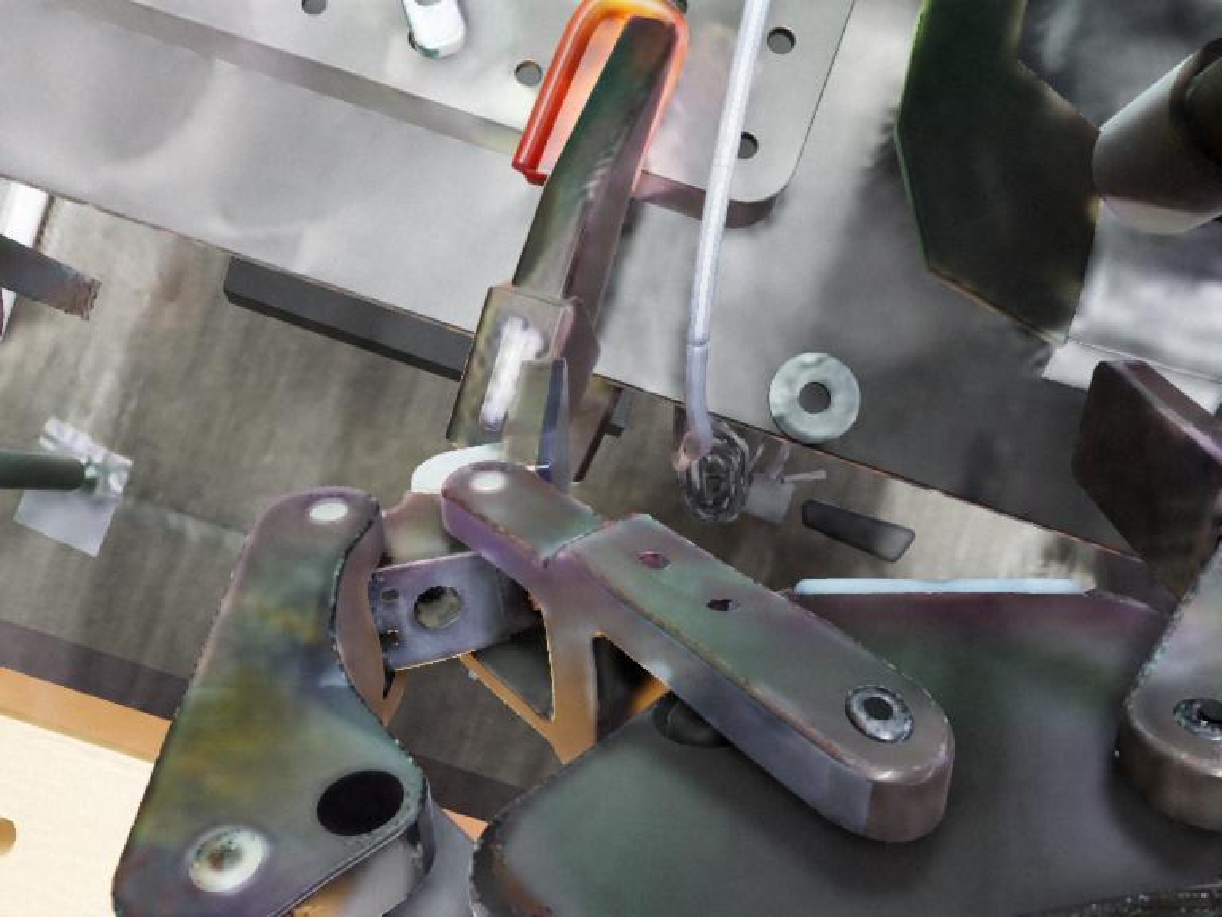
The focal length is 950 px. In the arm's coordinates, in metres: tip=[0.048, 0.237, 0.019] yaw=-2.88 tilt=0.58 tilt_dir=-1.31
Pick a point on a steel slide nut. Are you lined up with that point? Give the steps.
Steel slide nut: pixel (447, 21)
Where the gripper would land: (764, 406)
Gap right in the picture ≈ -0.072 m
Gap up in the picture ≈ 0.082 m
Picture right, in the arm's axes = (cos(yaw), sin(yaw)) = (cos(-2.88), sin(-2.88)) = (-0.966, -0.259)
Picture up, in the arm's axes = (-sin(yaw), cos(yaw)) = (0.259, -0.966)
Move = gap right × picture right + gap up × picture up = -0.072 × (-0.966, -0.259) + 0.082 × (0.259, -0.966) = (0.091, -0.061) m
Goal = tip + move = (0.048, 0.237) + (0.091, -0.061) = (0.139, 0.176) m
Length of the move = √(0.091² + (-0.061)²) = 0.110 m
Lined up (within 0.02 m)? 0.110 ≥ 0.02, so no
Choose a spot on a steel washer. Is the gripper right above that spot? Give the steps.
Steel washer: pixel (802, 430)
Where the gripper would land: (764, 406)
Gap right in the picture ≈ 0.009 m
Gap up in the picture ≈ -0.006 m
Picture right, in the arm's axes = (cos(yaw), sin(yaw)) = (cos(-2.88), sin(-2.88)) = (-0.966, -0.259)
Picture up, in the arm's axes = (-sin(yaw), cos(yaw)) = (0.259, -0.966)
Move = gap right × picture right + gap up × picture up = 0.009 × (-0.966, -0.259) + (-0.006) × (0.259, -0.966) = (-0.010, 0.003) m
Goal = tip + move = (0.048, 0.237) + (-0.010, 0.003) = (0.038, 0.240) m
Length of the move = √((-0.010)² + 0.003²) = 0.010 m
Lined up (within 0.02 m)? 0.010 < 0.02, so yes
